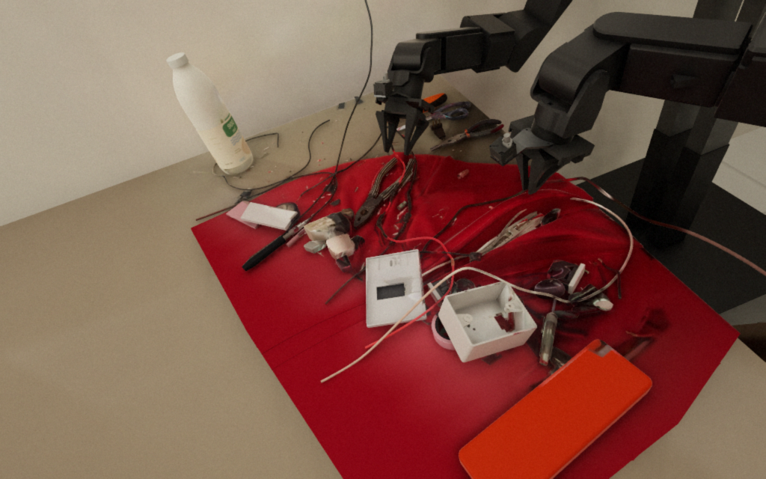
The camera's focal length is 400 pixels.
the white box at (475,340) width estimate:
4.2 in
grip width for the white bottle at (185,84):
3.4 in
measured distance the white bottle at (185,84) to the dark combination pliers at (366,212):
18.7 in
